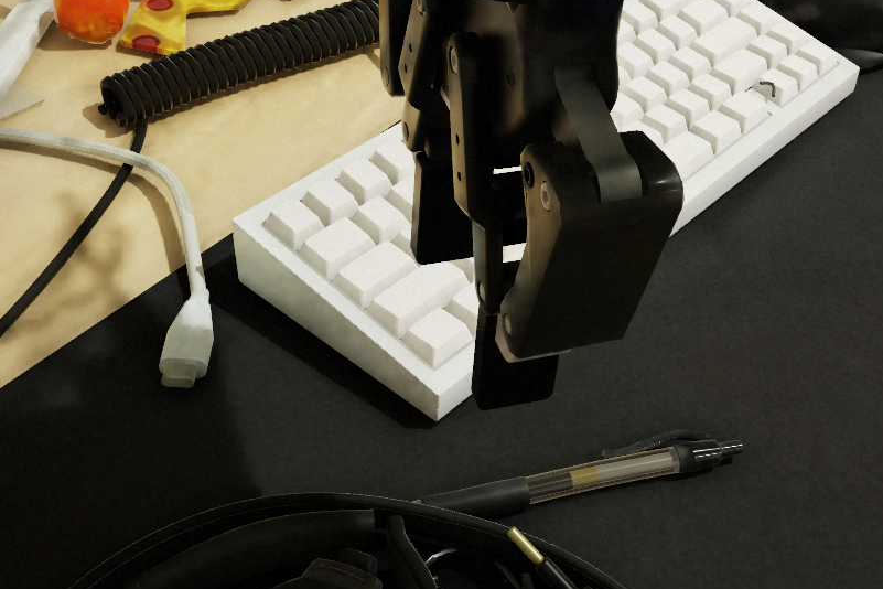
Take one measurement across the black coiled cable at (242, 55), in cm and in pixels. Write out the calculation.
Real span ≈ 2.6 cm
Edge pixels: (235, 33), (252, 82)
Span in pixels = √((252 - 235)² + (82 - 33)²) = 52 px
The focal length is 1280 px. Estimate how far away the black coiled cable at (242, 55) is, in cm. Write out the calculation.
Distance = focal length × real span / span in pixels = 1280 × 2.6 / 52 = 64.0 cm
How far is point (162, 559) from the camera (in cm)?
40.3
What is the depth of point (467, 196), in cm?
29.3
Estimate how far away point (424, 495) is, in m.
0.463
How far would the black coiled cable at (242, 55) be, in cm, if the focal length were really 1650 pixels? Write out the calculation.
Distance = focal length × real span / span in pixels = 1650 × 2.6 / 52 = 82.5 cm
